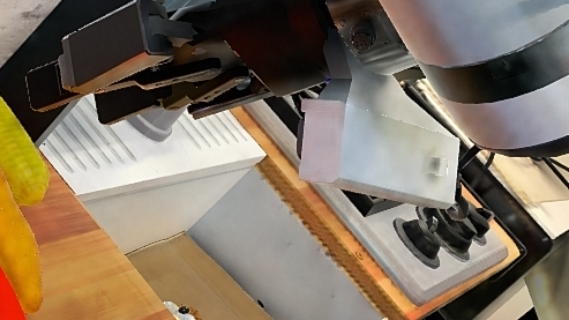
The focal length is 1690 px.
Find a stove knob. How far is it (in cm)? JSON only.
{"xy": [413, 228], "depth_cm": 131.8}
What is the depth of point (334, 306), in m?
1.259
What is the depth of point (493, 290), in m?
1.879
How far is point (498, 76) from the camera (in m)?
0.667
